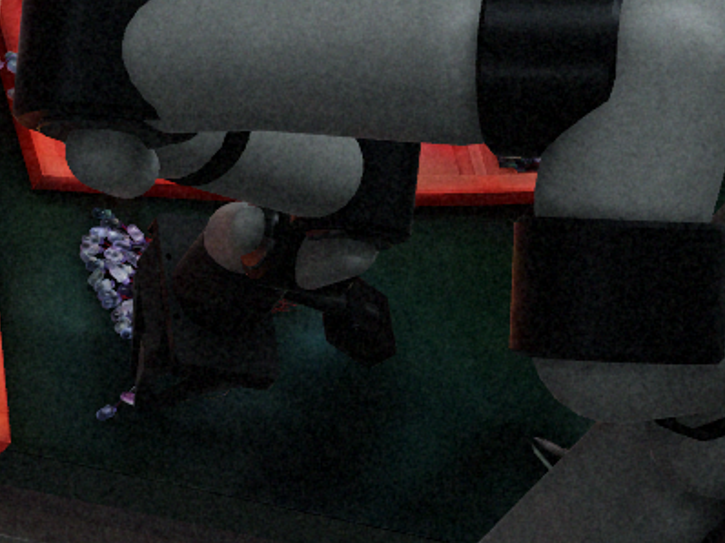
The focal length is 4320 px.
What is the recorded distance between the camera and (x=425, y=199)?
8.736 feet

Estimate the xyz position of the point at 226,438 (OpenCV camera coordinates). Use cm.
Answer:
(-7.8, 9.6, 249.1)

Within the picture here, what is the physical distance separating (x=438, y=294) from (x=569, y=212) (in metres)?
0.753

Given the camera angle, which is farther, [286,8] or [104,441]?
[104,441]

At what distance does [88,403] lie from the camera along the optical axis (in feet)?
8.053

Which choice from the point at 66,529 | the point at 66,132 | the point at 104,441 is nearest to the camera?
the point at 66,132

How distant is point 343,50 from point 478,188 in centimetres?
76.2

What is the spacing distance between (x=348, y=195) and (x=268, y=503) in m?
0.317

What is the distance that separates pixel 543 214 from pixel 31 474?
23.89 inches

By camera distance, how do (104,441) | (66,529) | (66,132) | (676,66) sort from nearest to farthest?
(676,66) → (66,132) → (104,441) → (66,529)

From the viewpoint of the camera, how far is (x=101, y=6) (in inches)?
77.51

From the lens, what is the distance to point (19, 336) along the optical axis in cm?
245.8

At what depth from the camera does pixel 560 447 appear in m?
2.601

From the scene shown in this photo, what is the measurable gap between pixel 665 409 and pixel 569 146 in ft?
0.409

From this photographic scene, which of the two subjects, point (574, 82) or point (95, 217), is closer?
point (574, 82)

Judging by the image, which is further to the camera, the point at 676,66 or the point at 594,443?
the point at 594,443

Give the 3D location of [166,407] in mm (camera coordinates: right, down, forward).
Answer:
(-111, 77, 2453)

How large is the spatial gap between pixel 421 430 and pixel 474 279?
5.30 inches

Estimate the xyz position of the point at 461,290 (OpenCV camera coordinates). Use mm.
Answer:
(61, 12, 2654)

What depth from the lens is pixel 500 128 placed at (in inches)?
74.88

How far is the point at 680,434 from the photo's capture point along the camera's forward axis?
196.2 cm

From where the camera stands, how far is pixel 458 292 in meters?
2.651

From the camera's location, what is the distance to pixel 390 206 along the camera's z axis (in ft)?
7.342
